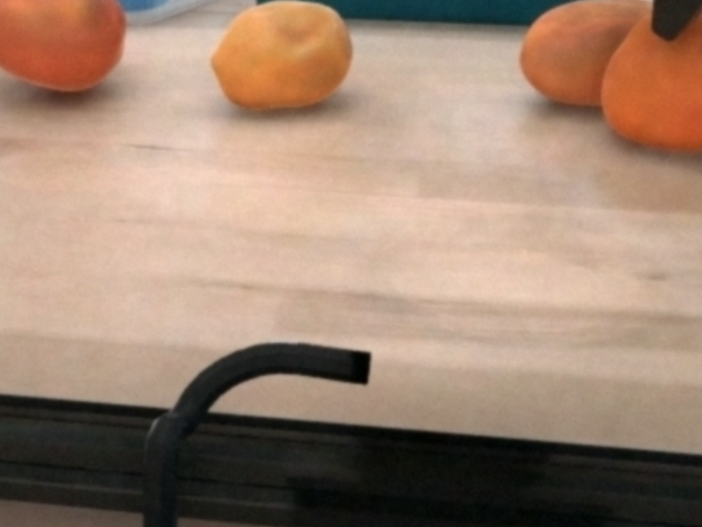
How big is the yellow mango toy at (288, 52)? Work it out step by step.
Physical size ≈ 7.4 cm
Edge pixels: (211, 60), (352, 47)
Apparent size = √((352 − 211)² + (60 − 47)²) = 142 px
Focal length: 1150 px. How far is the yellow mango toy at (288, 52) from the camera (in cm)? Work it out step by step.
Depth = focal length × physical size ÷ apparent size = 1150 × 7.4 ÷ 142 = 59.9 cm
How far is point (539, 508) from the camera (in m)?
0.281
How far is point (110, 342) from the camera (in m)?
0.363
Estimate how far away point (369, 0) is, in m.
0.765
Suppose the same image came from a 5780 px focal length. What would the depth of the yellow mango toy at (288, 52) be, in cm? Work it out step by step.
Depth = focal length × physical size ÷ apparent size = 5780 × 7.4 ÷ 142 = 301.2 cm
